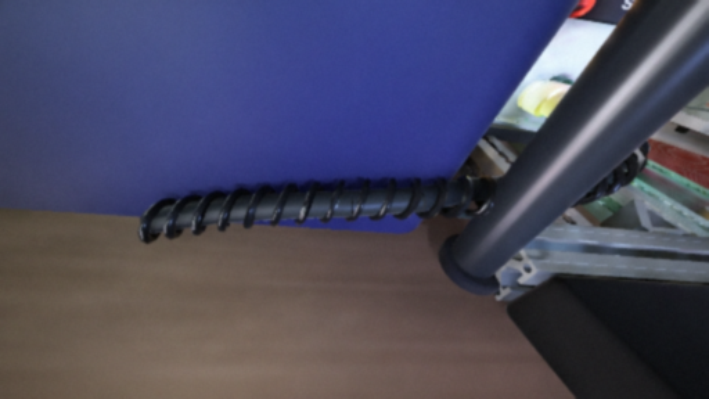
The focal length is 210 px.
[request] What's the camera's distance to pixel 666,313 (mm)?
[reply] 98mm from the camera.
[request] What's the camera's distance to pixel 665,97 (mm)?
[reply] 64mm from the camera.
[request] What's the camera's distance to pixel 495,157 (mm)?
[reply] 204mm from the camera.
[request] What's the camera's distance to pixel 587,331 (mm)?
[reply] 94mm from the camera.
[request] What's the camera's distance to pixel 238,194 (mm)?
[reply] 114mm from the camera.
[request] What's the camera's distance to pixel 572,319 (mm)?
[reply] 98mm from the camera.
